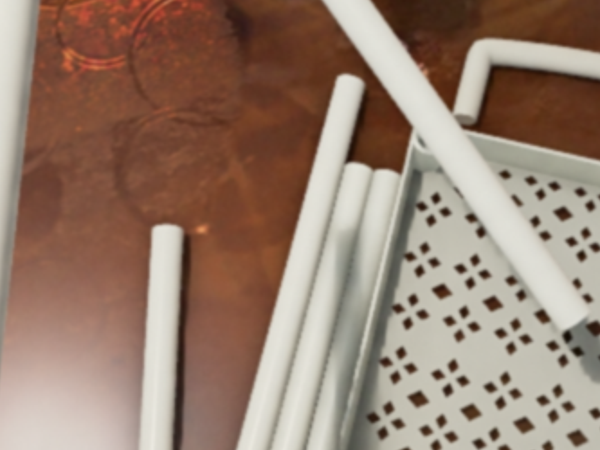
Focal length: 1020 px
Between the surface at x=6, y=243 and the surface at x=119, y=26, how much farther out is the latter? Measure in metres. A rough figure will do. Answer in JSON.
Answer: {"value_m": 0.35}
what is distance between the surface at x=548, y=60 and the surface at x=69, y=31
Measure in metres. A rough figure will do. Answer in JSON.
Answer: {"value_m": 0.26}
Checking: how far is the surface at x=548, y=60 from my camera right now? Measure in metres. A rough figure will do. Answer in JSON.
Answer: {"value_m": 0.55}
